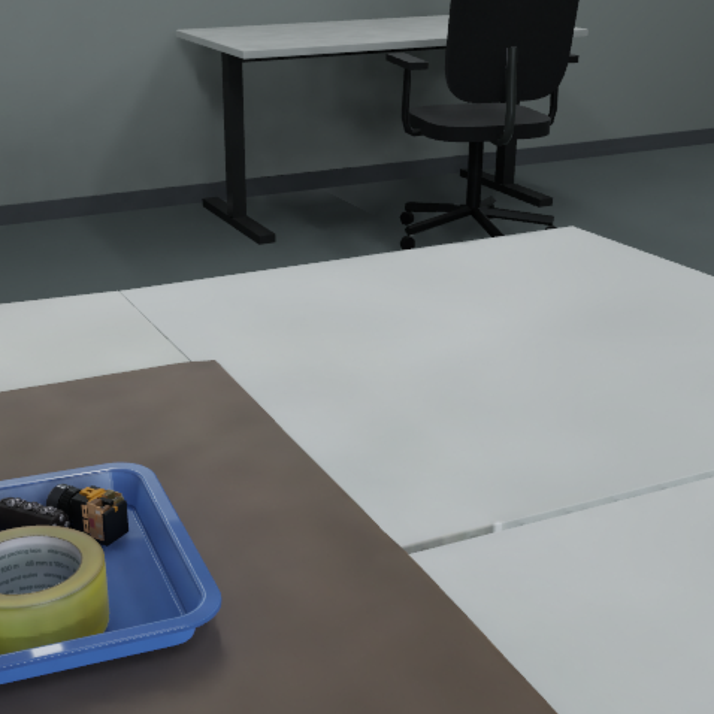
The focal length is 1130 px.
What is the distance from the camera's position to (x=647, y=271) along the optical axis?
1668 mm

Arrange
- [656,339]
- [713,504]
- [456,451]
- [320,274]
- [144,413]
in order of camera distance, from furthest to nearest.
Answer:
1. [320,274]
2. [656,339]
3. [144,413]
4. [456,451]
5. [713,504]

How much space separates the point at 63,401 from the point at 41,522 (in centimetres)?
32.3

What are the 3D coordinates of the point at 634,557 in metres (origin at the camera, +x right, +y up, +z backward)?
(0.227, -0.165, -0.927)

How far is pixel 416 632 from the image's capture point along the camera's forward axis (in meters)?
0.813

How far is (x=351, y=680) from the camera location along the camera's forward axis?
2.513ft

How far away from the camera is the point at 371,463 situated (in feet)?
3.514

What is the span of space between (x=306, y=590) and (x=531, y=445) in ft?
1.111

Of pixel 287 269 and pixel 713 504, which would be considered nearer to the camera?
pixel 713 504

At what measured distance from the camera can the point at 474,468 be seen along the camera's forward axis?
3.487ft

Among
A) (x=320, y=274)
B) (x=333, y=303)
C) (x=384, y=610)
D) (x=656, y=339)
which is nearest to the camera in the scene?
(x=384, y=610)

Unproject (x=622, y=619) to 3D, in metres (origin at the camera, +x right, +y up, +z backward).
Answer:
(0.199, -0.197, -0.847)

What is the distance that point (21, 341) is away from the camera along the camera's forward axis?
137.7cm

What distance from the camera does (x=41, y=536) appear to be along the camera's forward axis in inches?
32.48

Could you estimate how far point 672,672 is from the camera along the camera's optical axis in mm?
789

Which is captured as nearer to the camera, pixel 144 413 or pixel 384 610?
pixel 384 610

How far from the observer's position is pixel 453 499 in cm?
100.4

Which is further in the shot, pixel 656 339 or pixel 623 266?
pixel 623 266

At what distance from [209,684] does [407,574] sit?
0.635ft

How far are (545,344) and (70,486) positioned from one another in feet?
2.157

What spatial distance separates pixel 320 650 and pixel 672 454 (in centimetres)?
45.8

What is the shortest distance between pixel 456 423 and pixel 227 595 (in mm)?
384

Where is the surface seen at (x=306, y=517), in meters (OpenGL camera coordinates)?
(-0.043, -0.139, -0.967)
